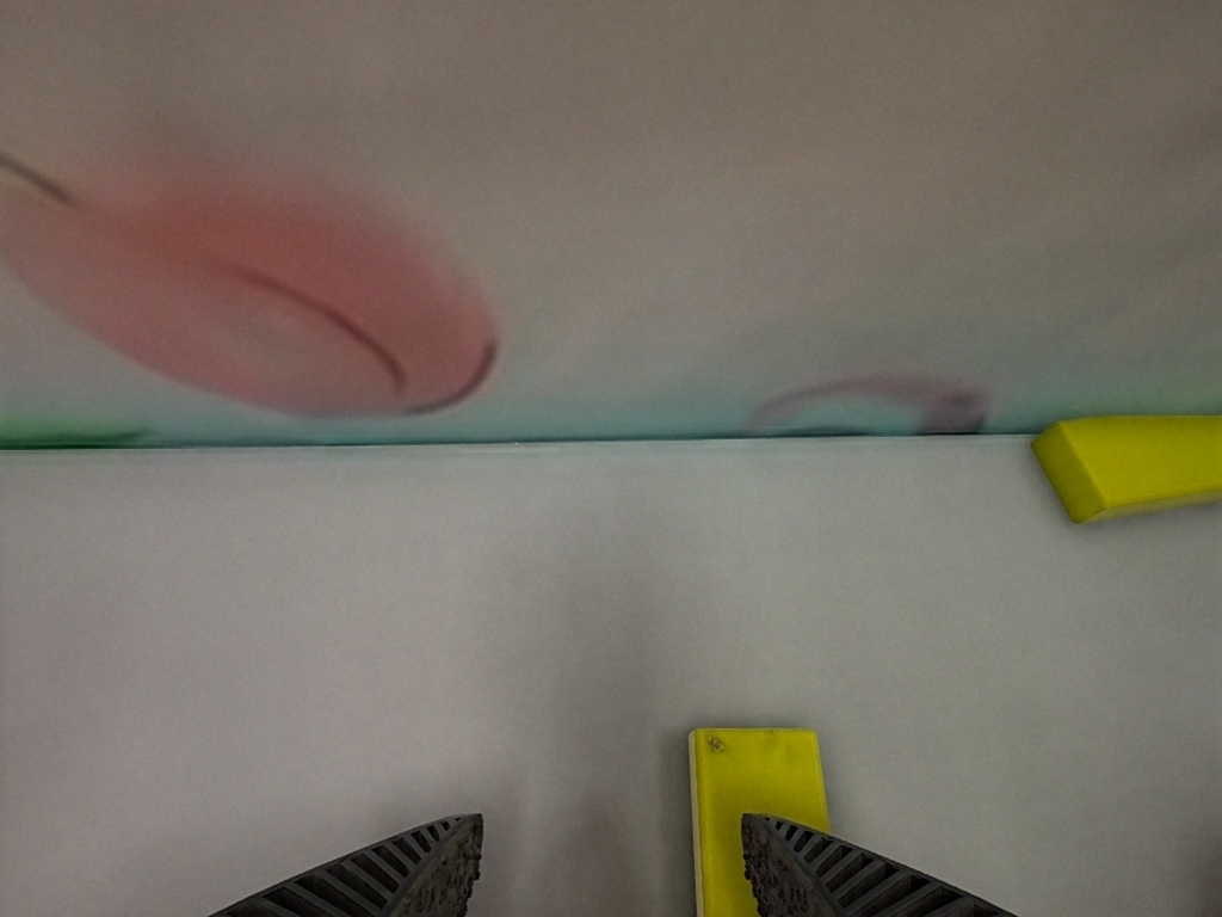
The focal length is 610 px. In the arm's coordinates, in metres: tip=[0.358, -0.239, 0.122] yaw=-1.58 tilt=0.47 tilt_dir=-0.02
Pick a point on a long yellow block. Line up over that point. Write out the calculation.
Long yellow block: pixel (1133, 450)
Where the gripper would land: (611, 819)
Error right in the picture ≈ 0.160 m
Error up in the picture ≈ 0.096 m
Picture right, in the arm's axes = (cos(yaw), sin(yaw)) = (cos(-1.58), sin(-1.58)) = (-0.009, -1.000)
Picture up, in the arm's axes = (-sin(yaw), cos(yaw)) = (1.000, -0.009)
Move = error right × picture right + error up × picture up = 0.160 × (-0.009, -1.000) + 0.096 × (1.000, -0.009) = (0.095, -0.161) m
Target = tip + move = (0.358, -0.239) + (0.095, -0.161) = (0.453, -0.400) m
Distance to move = √(0.095² + (-0.161)²) = 0.187 m
Lined up to begin with (within 0.02 m)? 0.187 ≥ 0.02, so no
